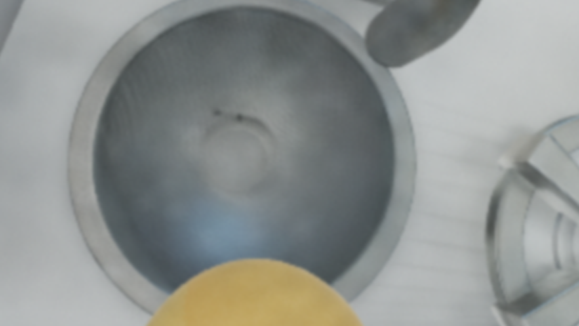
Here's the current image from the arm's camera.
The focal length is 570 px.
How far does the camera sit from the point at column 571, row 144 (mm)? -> around 288 millimetres
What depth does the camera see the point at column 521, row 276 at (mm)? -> around 282 millimetres
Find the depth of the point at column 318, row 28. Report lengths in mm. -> around 274 millimetres
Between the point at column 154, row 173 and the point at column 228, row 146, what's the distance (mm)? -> around 49 millimetres
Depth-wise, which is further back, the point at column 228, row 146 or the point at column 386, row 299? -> the point at column 228, row 146
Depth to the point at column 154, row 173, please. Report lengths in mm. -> around 308 millimetres
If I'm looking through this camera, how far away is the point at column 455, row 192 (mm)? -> around 285 millimetres
